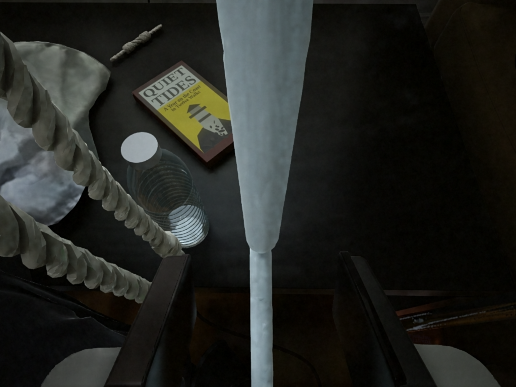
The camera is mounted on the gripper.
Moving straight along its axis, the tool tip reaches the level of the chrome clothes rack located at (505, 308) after sixteen centimetres.
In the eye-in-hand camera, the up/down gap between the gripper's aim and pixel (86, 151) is three centimetres up.
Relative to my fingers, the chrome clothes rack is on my right.
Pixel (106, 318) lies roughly forty-one centimetres from the fingertips.
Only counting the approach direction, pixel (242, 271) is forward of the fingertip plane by twenty-seven centimetres.
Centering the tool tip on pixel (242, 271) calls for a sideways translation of two centimetres to the left.
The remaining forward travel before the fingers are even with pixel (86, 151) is three centimetres.
